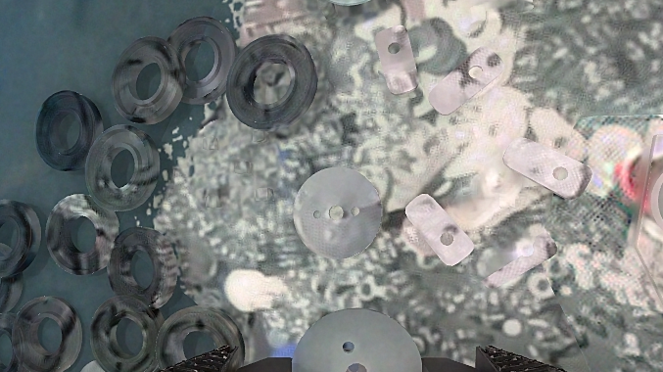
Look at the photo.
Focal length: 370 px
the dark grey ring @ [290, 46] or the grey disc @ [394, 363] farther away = dark grey ring
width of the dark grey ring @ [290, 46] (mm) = 47
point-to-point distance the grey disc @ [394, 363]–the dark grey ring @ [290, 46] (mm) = 149
